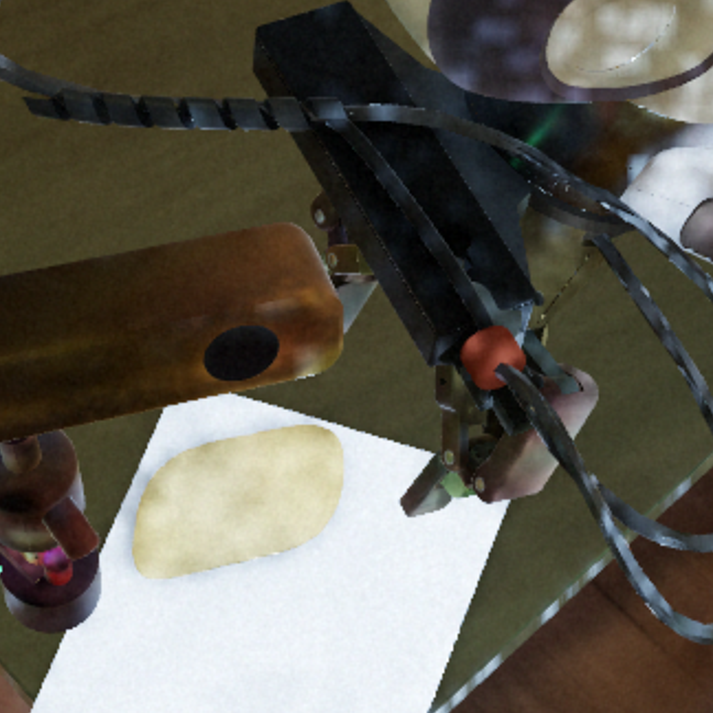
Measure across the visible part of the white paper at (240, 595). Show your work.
Real span ≈ 16.2 cm
Edges: (105, 543), (442, 673)
Apparent span = √((442 - 105)² + (673 - 543)²) = 361 px
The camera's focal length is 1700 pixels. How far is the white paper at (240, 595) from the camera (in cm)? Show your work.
Distance = focal length · real span / apparent span = 1700 · 16.2 / 361 = 76.3 cm
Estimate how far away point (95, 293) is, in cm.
42.3
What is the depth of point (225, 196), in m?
0.87
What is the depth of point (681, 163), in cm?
55.0
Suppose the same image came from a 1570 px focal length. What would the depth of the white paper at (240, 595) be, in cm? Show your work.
Distance = focal length · real span / apparent span = 1570 · 16.2 / 361 = 70.5 cm
